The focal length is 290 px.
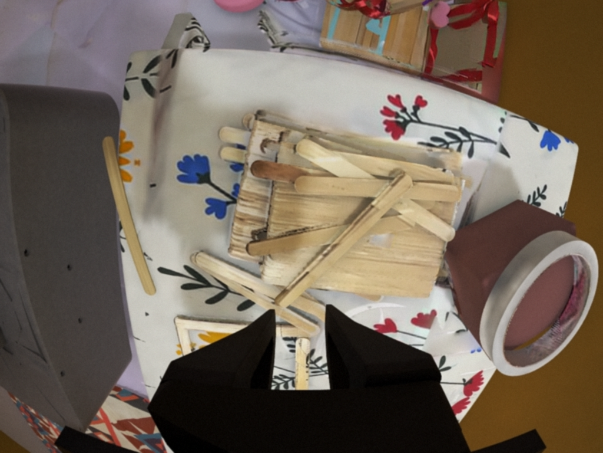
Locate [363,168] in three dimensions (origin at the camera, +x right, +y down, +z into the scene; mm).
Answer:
(36, -34, 167)

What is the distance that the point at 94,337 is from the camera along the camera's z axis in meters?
0.333

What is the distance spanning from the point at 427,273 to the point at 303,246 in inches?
3.48

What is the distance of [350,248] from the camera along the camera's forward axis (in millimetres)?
185

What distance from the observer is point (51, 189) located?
0.228 m

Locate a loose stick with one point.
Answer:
(314,154)

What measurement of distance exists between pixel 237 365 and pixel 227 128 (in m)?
0.159

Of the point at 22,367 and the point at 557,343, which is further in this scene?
the point at 22,367

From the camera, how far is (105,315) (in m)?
0.363

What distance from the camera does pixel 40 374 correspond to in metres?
0.245

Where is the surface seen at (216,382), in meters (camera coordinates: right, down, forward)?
(-0.020, 0.036, 0.060)

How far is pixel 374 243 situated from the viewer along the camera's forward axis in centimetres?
18.3

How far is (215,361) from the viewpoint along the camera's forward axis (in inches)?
2.74

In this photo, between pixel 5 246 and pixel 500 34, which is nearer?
pixel 5 246

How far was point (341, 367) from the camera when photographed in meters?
0.114

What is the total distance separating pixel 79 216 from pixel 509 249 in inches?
16.51

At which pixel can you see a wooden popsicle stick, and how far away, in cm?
(132, 240), 21.3 cm

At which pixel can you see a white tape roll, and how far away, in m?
[549, 254], 0.118 m

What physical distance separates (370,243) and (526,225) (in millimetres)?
113

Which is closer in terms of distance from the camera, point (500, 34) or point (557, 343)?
point (557, 343)
